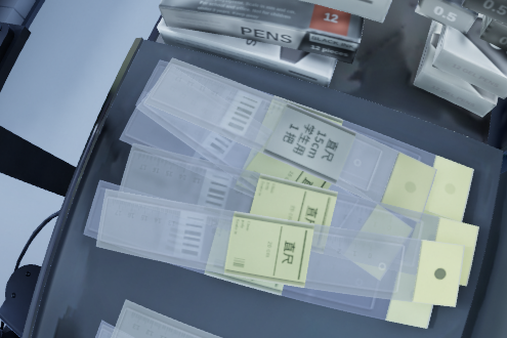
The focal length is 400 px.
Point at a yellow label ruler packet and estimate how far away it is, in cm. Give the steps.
Pixel: (225, 107)
Opposite edges: (158, 77), (428, 194)
Apparent span = √((428 − 158)² + (194 − 77)²) = 294 px
Physical span ≈ 20.8 cm
Distance from the camera = focal length × physical span / apparent span = 400 × 20.8 / 294 = 28.3 cm
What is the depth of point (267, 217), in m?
0.253
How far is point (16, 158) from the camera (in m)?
0.355
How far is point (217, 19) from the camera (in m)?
0.263
